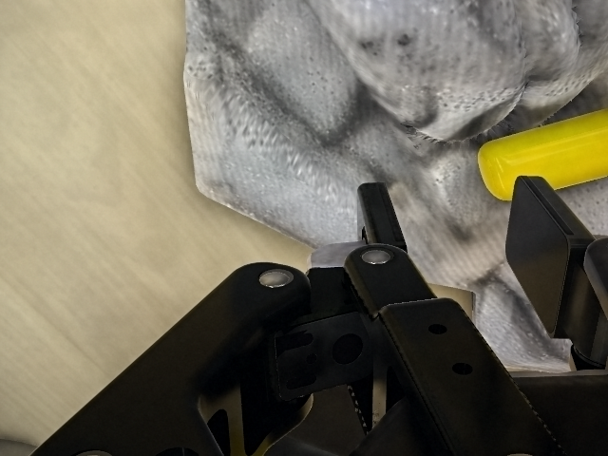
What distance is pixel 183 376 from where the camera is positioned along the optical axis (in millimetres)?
96

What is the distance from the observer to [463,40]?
18.5 centimetres

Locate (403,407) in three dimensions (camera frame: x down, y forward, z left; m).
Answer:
(0.023, 0.091, -0.013)

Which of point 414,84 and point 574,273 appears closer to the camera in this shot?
point 574,273

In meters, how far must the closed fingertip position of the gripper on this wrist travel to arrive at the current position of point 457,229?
0.09

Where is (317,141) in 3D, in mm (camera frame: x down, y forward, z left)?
(-31, 254, -5)

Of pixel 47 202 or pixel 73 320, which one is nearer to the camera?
pixel 47 202

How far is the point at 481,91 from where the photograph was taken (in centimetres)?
20.5

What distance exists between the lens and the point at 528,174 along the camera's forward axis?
223 mm

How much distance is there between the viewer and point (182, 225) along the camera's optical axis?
27.2 centimetres

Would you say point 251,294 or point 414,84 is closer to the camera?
point 251,294

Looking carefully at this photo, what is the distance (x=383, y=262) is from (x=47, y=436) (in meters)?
0.26

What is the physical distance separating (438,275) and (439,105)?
8.2cm

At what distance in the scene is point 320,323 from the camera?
11.9 centimetres

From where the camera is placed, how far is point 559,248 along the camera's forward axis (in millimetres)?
139

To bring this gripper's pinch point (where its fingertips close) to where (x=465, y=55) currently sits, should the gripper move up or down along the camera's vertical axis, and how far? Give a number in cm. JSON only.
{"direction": "up", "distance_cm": 4.4}

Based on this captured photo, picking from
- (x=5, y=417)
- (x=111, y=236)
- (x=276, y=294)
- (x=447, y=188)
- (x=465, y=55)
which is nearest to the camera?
(x=276, y=294)

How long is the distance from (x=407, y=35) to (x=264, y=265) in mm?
90

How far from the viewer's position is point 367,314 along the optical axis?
110mm

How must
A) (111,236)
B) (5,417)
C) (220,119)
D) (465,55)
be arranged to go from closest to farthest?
(465,55)
(220,119)
(111,236)
(5,417)

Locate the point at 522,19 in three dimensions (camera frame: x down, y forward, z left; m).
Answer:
(-0.055, 0.189, -0.058)

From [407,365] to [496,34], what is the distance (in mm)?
122

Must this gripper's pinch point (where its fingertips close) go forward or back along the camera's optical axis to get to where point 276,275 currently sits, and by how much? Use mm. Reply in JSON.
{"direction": "back", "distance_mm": 51}

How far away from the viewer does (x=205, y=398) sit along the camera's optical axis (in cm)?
9.7

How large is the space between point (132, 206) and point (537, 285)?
0.17 meters

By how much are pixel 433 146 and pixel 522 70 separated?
0.173 feet

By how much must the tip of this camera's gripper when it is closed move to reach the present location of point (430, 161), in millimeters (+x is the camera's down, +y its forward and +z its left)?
(-21, 74, -9)
